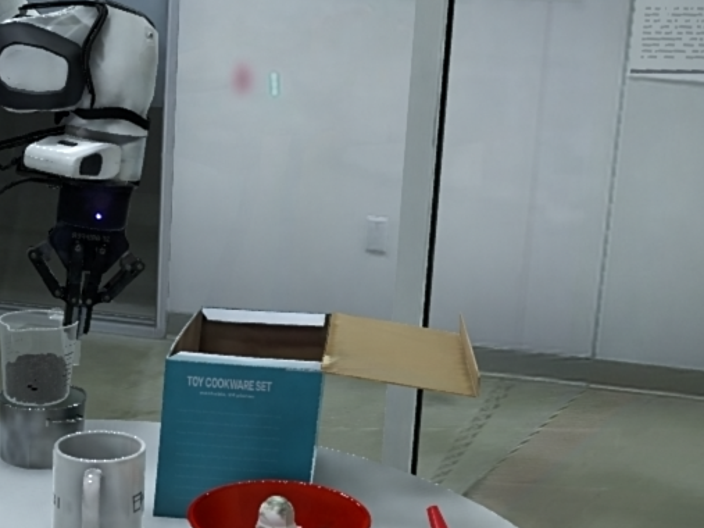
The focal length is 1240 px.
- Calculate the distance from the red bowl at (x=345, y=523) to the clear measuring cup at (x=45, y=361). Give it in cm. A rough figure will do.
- About 37 cm.
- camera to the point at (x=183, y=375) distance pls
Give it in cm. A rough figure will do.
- About 117 cm.
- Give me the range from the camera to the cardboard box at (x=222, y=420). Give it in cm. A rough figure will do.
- About 118 cm.
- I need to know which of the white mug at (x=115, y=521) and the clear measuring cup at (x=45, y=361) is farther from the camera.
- The clear measuring cup.
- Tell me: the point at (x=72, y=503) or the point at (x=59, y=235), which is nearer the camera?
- The point at (x=72, y=503).
